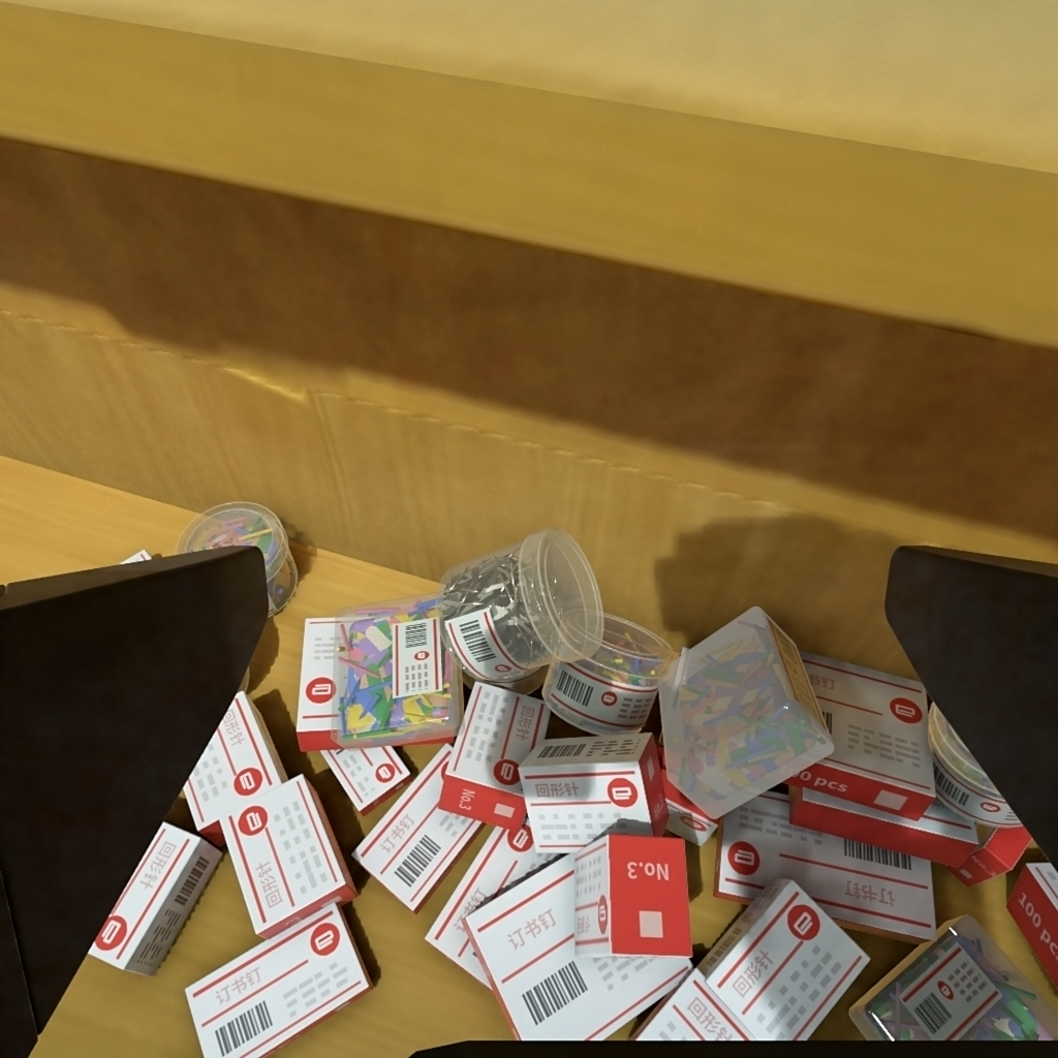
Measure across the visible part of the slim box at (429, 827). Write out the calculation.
Actual span ≈ 3.8 cm
Opposite edges: (397, 800), (462, 855)
Span in the image = √((462 − 397)² + (855 − 800)²) = 85 px
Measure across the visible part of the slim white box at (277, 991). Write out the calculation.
Actual span ≈ 3.8 cm
Opposite edges: (252, 948), (303, 1034)
Span in the image = √((303 − 252)² + (1034 − 948)²) = 100 px
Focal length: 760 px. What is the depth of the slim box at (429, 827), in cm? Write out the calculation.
Distance = focal length × actual span ÷ span in the image = 760 × 3.8 ÷ 85 = 34.0 cm
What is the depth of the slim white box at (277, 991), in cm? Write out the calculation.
Distance = focal length × actual span ÷ span in the image = 760 × 3.8 ÷ 100 = 28.9 cm
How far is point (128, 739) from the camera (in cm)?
7.5
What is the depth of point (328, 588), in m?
0.427
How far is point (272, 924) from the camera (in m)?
0.303
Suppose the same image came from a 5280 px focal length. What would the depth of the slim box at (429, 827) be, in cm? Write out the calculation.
Distance = focal length × actual span ÷ span in the image = 5280 × 3.8 ÷ 85 = 236.0 cm
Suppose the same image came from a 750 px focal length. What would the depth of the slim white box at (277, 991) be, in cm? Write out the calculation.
Distance = focal length × actual span ÷ span in the image = 750 × 3.8 ÷ 100 = 28.5 cm
